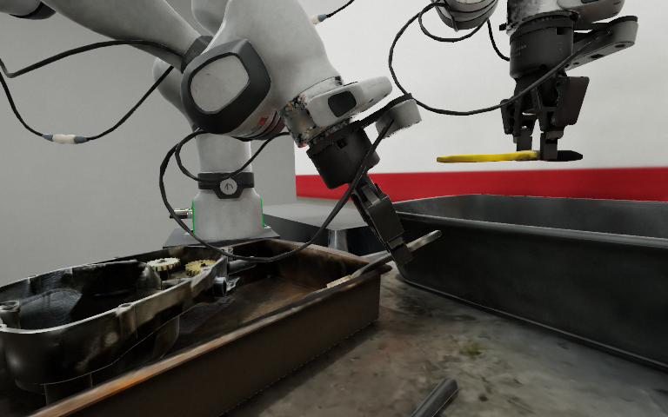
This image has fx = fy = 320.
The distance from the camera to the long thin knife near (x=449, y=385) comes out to 27 cm.
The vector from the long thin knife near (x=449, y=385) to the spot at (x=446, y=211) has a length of 47 cm.
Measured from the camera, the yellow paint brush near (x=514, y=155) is 45 cm away.
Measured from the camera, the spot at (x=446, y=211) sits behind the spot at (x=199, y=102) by 34 cm.
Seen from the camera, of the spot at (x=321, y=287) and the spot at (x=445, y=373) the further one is the spot at (x=321, y=287).
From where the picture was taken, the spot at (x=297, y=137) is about 37 cm away.
